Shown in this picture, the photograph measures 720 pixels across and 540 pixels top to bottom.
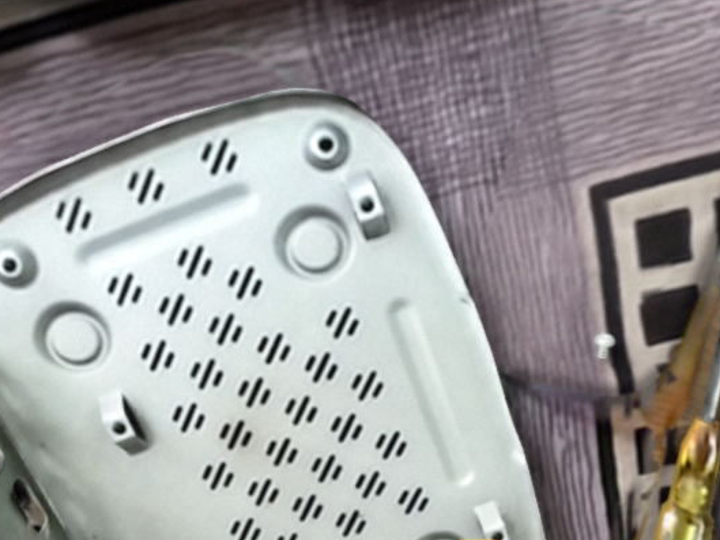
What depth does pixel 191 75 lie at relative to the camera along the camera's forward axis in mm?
133

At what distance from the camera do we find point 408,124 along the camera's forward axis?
140 millimetres

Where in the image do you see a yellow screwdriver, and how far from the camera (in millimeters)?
(696, 490), 155 millimeters

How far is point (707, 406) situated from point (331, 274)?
0.11 meters

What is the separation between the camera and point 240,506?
0.490ft

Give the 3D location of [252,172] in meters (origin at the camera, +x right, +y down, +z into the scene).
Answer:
(-0.025, -0.023, 0.134)

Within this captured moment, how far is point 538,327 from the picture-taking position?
0.15 meters

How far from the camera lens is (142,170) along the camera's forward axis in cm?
13.1

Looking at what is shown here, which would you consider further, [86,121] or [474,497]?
[474,497]

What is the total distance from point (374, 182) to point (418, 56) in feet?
0.10

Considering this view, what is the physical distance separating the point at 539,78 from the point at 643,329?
0.07 meters

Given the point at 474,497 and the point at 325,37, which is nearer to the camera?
the point at 325,37

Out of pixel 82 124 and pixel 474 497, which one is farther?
pixel 474 497

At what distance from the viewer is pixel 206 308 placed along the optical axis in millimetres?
139

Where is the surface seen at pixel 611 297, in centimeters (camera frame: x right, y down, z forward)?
(6.6, 0.7, 15.3)

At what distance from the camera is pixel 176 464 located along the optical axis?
0.477 feet

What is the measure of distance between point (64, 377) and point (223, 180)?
0.06m

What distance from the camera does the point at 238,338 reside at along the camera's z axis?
0.462 ft
